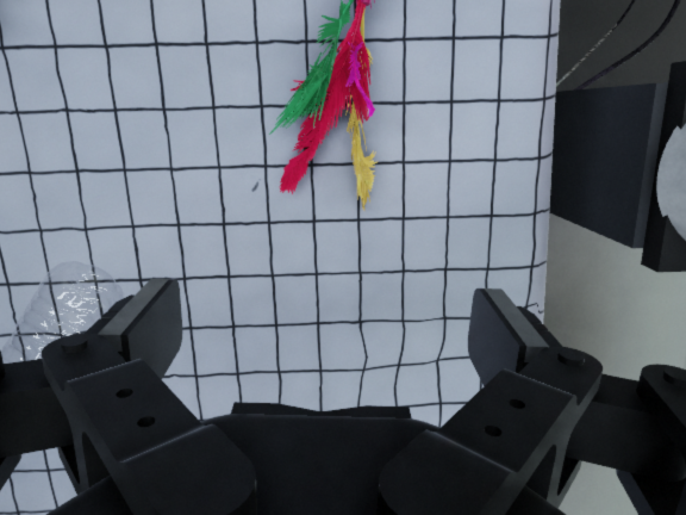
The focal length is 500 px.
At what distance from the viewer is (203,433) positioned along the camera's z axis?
6.6 centimetres

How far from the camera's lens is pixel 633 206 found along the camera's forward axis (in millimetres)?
452

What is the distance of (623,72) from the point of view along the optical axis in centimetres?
89.9

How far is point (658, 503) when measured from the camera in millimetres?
94

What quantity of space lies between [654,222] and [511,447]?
1.465ft

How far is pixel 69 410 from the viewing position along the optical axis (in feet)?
0.28

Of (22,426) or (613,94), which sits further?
(613,94)

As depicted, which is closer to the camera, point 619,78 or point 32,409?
point 32,409

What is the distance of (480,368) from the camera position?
138mm

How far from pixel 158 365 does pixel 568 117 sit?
55.4 cm

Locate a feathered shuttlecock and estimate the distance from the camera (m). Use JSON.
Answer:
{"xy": [338, 70], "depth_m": 0.373}

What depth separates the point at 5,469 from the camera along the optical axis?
0.10 m

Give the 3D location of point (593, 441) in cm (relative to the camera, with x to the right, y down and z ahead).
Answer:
(5.0, 3.7, 10.1)

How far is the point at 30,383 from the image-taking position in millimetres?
97

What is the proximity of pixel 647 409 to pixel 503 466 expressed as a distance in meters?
0.05

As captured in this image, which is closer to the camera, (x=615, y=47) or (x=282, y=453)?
(x=282, y=453)

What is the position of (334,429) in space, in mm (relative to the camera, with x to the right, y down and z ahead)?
(-1, 28, 81)

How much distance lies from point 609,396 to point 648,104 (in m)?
0.41
